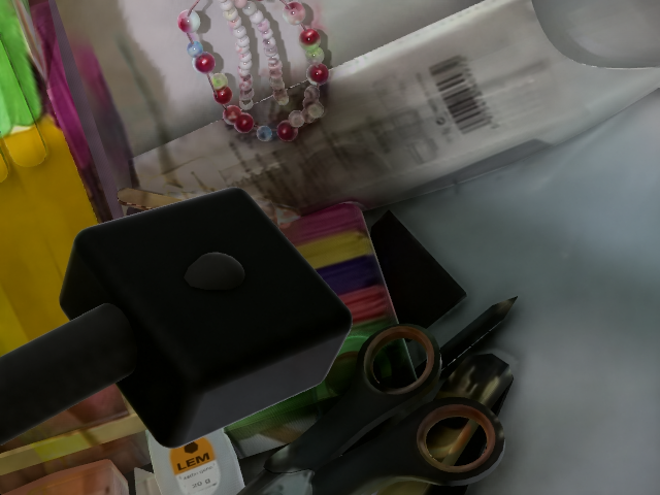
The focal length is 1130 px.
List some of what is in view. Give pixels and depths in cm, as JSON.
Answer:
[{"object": "scissors", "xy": [365, 397], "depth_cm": 40.6}, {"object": "black pencil", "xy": [495, 315], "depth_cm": 44.3}]

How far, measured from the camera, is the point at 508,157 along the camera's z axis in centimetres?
49.7

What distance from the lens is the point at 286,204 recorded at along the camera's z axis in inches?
19.69

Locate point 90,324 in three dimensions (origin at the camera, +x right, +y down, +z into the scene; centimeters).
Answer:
(-4.3, 1.4, 20.2)

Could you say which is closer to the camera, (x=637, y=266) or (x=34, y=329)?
(x=34, y=329)

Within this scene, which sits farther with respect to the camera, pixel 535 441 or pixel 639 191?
pixel 639 191

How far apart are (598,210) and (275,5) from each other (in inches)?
6.24

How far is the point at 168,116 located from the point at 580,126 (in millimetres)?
181

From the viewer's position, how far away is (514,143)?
0.491m

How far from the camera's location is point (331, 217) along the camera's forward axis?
479 millimetres

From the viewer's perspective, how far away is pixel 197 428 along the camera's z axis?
0.677 feet

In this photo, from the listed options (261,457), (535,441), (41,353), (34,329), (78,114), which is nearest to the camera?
(41,353)

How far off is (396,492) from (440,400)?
3.6 cm

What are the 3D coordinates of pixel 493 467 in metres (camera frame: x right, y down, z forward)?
(0.057, 0.076, 0.391)

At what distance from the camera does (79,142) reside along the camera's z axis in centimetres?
33.5

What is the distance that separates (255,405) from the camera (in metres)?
0.216

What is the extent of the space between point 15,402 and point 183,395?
1.11 inches

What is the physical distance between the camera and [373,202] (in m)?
0.505
